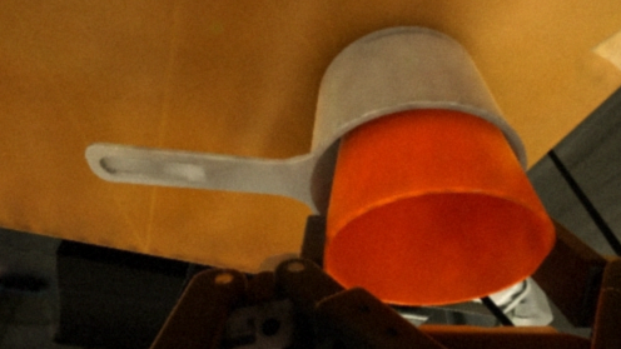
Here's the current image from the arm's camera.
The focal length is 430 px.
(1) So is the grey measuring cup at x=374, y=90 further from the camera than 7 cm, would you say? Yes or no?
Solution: Yes
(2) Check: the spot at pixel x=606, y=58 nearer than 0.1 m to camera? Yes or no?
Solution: No
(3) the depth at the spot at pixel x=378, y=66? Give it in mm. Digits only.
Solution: 163
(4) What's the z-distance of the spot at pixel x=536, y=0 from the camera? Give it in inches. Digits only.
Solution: 6.9
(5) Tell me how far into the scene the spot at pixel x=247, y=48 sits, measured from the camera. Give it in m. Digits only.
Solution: 0.195
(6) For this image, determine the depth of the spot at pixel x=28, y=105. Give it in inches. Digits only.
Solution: 8.8
